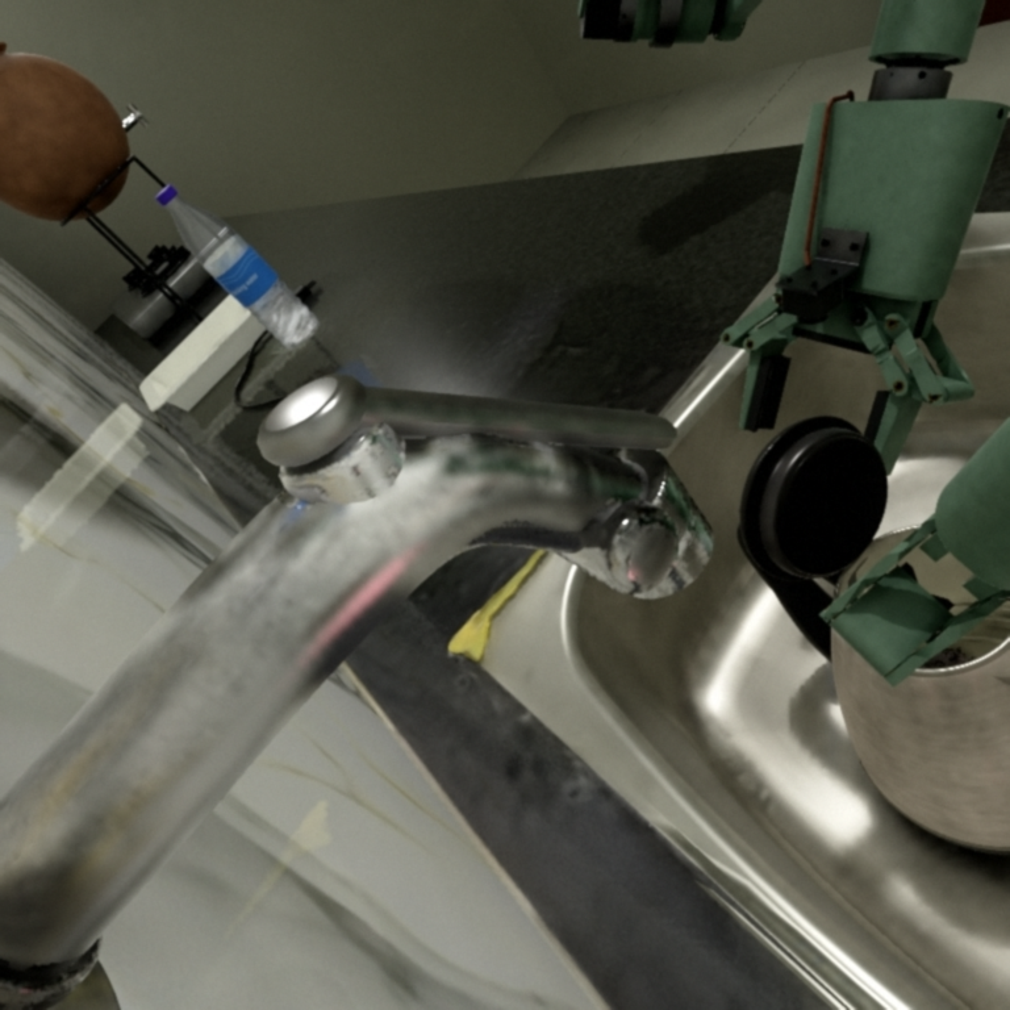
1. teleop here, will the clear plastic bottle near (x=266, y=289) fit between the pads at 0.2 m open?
yep
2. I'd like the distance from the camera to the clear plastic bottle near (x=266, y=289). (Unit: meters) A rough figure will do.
1.1 m
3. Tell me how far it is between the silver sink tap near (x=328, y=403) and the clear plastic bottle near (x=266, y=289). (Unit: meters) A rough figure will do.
1.1 m
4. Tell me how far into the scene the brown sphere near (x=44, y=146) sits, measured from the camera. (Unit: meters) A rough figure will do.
1.4 m
